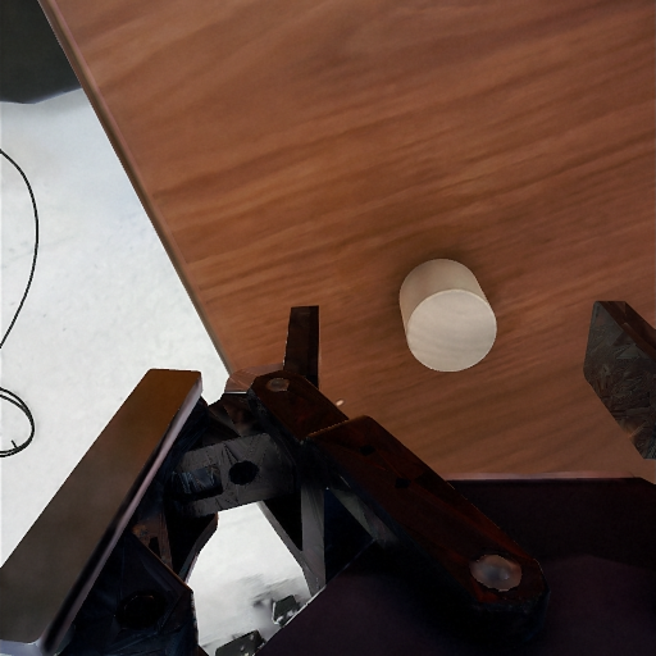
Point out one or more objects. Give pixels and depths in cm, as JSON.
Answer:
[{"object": "natural wood cylinder", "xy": [467, 326], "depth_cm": 20.4}]

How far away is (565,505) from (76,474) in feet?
0.224

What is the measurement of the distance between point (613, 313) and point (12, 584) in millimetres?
132

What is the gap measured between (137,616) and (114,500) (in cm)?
1.7

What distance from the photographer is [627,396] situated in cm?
14.3

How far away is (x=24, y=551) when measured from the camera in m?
0.076

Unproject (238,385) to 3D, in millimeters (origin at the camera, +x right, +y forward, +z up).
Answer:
(-18, 130, -11)

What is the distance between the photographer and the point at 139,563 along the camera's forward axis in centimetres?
8.0

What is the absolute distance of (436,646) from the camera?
7.1 cm

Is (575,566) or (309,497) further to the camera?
(309,497)

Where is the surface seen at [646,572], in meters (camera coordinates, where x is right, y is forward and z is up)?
(0.039, 0.080, -0.030)

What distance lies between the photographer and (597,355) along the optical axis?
0.519 feet

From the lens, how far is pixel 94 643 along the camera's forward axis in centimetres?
7.0

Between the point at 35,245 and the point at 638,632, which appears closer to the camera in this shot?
the point at 638,632

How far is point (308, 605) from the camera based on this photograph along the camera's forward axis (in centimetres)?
7.9

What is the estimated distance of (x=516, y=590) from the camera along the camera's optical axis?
0.071m

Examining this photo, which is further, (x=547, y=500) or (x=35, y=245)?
(x=35, y=245)
